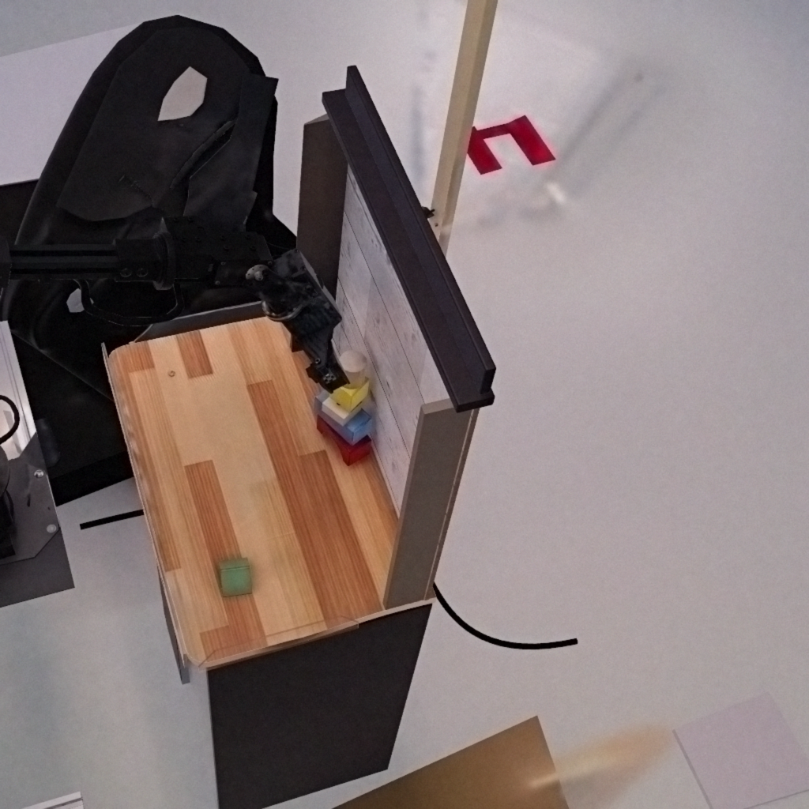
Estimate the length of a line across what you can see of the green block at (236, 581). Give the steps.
Real size: about 3.8 cm
Edge pixels: (233, 559), (238, 595)
Apparent size = sqrt((238 - 233)^2 + (595 - 559)^2) = 36 px
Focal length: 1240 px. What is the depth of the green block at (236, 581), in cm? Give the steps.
Depth = focal length * real size / apparent size = 1240 * 3.8 / 36 = 130.9 cm
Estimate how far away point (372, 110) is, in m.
1.066
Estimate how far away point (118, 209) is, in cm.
148.2
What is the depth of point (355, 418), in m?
1.295
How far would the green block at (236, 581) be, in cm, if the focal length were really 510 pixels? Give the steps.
Depth = focal length * real size / apparent size = 510 * 3.8 / 36 = 53.8 cm
